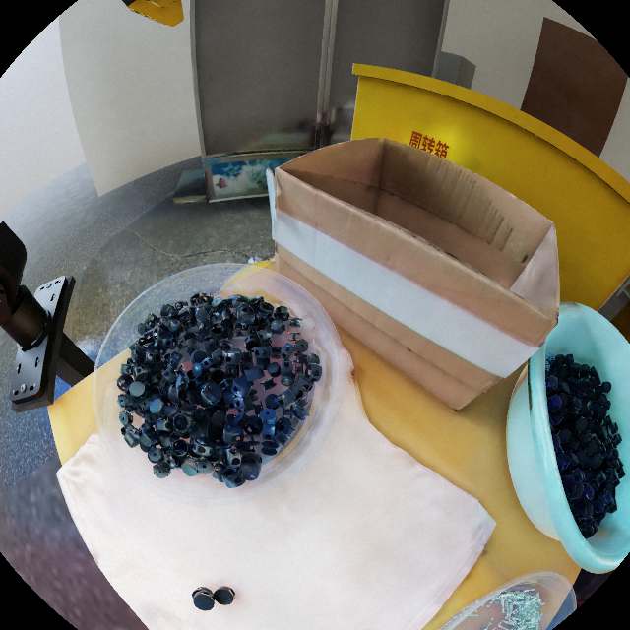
Please verify whether the lens is less than 20 in from the spot at 221,516.
Yes.
distance from the brown cardboard box at 400,222 to the spot at 177,540?
20 in.
Tell me which of the spot at 177,540 and the brown cardboard box at 400,222 sits nearer to the lens.
The spot at 177,540.
dist the spot at 291,197 to the spot at 434,250?
5 in.
What distance is the spot at 291,197 from the camera at?
9 in.
